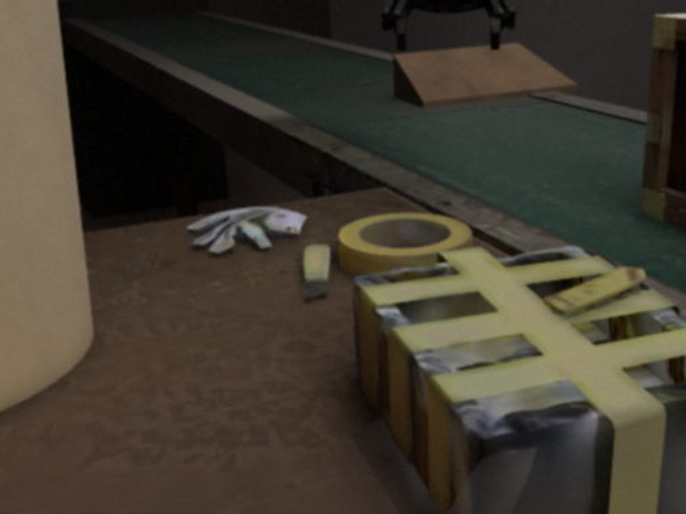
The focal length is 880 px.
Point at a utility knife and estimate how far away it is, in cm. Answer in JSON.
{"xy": [317, 252], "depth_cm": 73.8}
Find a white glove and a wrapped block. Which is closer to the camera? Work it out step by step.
White glove: at (257, 222), depth ≈ 80.1 cm
Wrapped block: at (624, 428), depth ≈ 36.8 cm
Comparison: 36.8 < 80.1
Answer: wrapped block
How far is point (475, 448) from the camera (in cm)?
36.4
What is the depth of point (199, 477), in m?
0.453
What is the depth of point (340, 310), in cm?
64.9
